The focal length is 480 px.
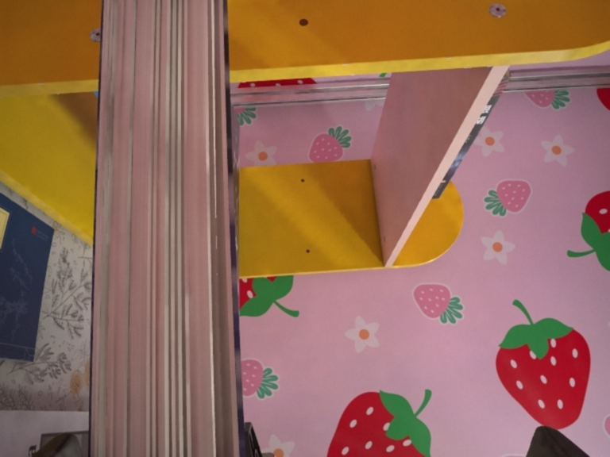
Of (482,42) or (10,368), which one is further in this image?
(10,368)

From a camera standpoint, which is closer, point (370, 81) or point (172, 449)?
point (172, 449)

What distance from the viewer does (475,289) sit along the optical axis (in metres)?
0.89

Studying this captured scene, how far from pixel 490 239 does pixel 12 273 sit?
2.552 ft

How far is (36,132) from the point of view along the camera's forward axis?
0.46 metres

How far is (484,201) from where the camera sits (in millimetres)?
922

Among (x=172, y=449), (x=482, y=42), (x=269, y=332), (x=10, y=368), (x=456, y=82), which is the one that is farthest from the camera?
(x=269, y=332)

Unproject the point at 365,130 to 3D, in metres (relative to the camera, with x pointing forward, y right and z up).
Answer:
(0.955, 0.121, 0.195)

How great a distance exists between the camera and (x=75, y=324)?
0.54 m

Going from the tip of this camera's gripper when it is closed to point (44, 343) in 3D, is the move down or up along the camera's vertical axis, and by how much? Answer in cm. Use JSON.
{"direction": "down", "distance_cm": 6.8}

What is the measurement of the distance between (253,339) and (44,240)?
1.583ft

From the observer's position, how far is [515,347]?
0.87 metres

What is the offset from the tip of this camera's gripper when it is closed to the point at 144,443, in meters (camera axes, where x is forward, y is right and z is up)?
(0.006, -0.035, -0.001)

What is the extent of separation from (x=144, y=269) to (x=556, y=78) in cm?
104.8

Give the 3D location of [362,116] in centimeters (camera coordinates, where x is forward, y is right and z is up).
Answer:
(96.2, 11.5, 22.5)

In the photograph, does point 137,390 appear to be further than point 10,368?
No

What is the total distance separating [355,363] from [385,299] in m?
0.13

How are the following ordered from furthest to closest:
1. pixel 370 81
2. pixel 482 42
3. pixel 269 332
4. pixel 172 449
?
pixel 370 81, pixel 269 332, pixel 482 42, pixel 172 449

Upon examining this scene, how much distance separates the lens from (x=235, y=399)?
0.11 m

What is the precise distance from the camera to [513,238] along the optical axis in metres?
0.91

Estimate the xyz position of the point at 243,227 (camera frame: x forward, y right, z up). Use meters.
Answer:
(0.800, -0.102, 0.002)

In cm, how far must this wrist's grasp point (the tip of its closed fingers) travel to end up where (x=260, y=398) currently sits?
80.8

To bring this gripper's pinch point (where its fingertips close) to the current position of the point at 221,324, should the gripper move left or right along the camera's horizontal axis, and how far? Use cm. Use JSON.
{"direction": "left", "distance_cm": 1.9}

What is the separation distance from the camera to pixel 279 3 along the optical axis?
323 millimetres

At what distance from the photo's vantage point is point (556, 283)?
88.8 centimetres

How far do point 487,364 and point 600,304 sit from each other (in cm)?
23.9

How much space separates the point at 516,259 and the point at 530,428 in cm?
29.9
